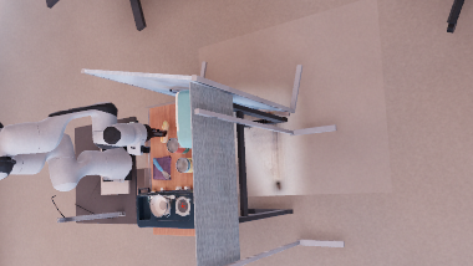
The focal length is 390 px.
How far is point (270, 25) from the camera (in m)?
2.327
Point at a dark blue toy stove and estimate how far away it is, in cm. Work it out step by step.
Location: (146, 218)
Edges: (164, 187), (166, 228)
Span in the image = sqrt((166 - 164)^2 + (228 - 187)^2) = 41 px
Actual span: about 17.9 cm
Depth = focal length * actual span / span in the image = 390 * 17.9 / 41 = 170.3 cm
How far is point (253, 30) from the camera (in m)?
2.393
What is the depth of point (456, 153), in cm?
176.8
